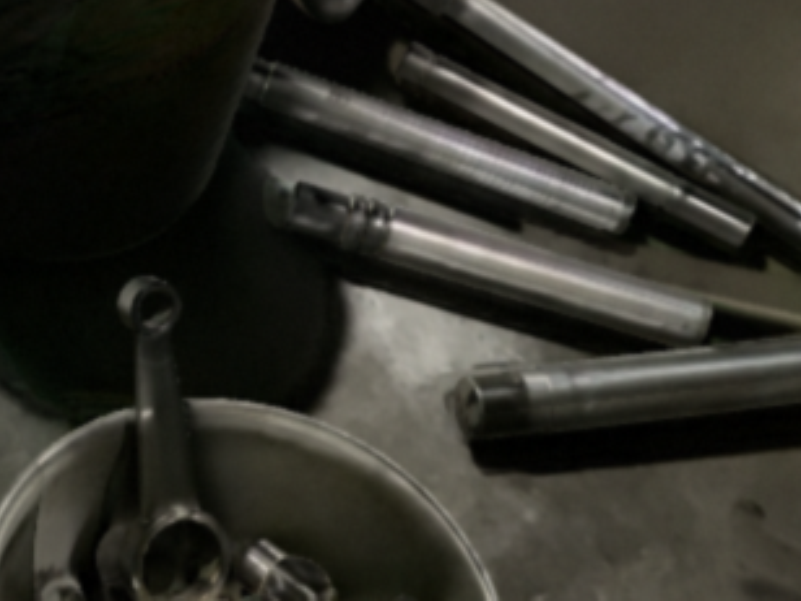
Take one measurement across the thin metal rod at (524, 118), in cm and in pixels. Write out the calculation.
True size: about 19.1 cm
Opposite edges: (403, 57), (748, 233)
Size in pixels = sqrt((748 - 403)^2 + (233 - 57)^2) = 387 px
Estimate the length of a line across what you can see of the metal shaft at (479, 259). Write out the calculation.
True size: about 20.7 cm
Opposite edges: (289, 202), (706, 327)
Size in pixels = sqrt((706 - 289)^2 + (327 - 202)^2) = 435 px
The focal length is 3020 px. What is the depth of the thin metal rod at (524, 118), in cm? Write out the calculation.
Depth = focal length * true size / size in pixels = 3020 * 19.1 / 387 = 149.0 cm
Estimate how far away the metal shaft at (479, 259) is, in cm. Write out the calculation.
Depth = focal length * true size / size in pixels = 3020 * 20.7 / 435 = 143.7 cm
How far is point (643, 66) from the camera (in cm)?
157.1
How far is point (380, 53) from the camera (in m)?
1.535
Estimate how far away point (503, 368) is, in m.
1.420
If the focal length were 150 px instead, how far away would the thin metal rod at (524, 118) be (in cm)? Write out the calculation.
Depth = focal length * true size / size in pixels = 150 * 19.1 / 387 = 7.4 cm
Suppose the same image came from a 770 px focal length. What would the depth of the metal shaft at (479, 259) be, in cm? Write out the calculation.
Depth = focal length * true size / size in pixels = 770 * 20.7 / 435 = 36.6 cm
